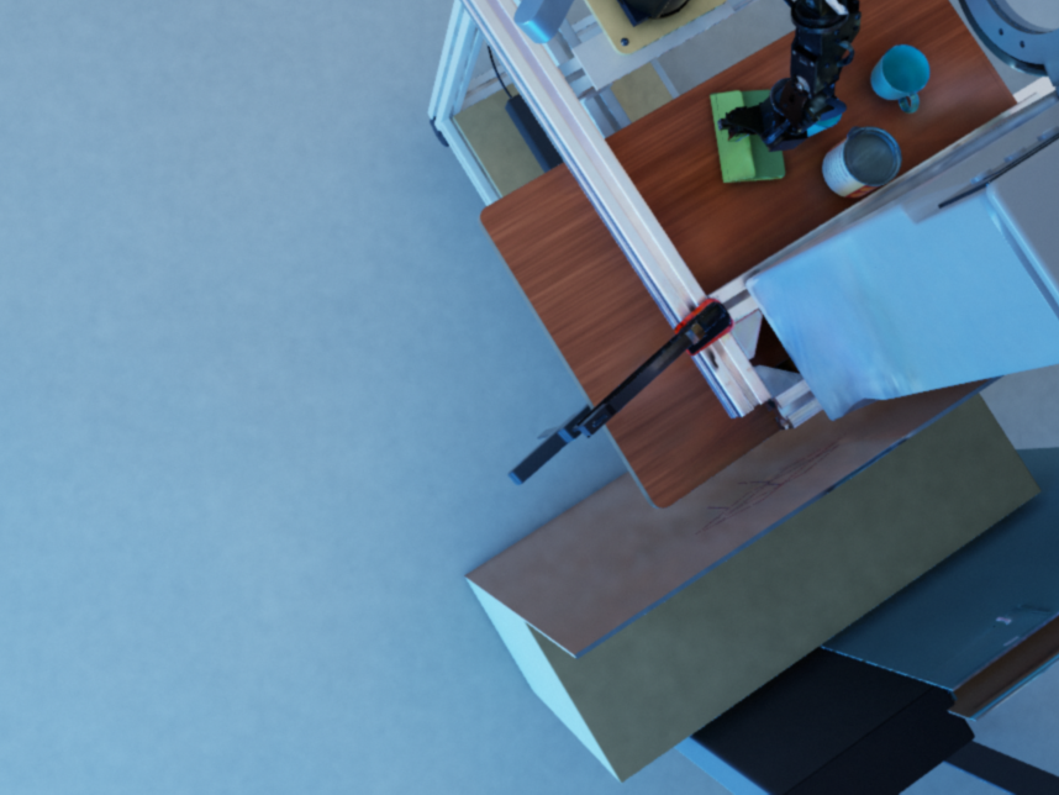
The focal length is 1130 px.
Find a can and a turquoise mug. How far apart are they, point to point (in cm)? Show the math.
Can: at (836, 170), depth: about 122.2 cm
Turquoise mug: at (906, 70), depth: about 126.7 cm
Offset in the image plane: about 15.1 cm
Depth offset = 126.7 - 122.2 = 4.5 cm
Total distance = sqrt(offset in the image plane^2 + depth offset^2) = sqrt(15.1^2 + 4.5^2) = 15.8 cm
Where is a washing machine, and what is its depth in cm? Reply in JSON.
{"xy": [885, 304], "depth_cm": 93.7}
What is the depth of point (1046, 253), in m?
0.740
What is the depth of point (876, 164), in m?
1.208
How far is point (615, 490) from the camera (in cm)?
179.3
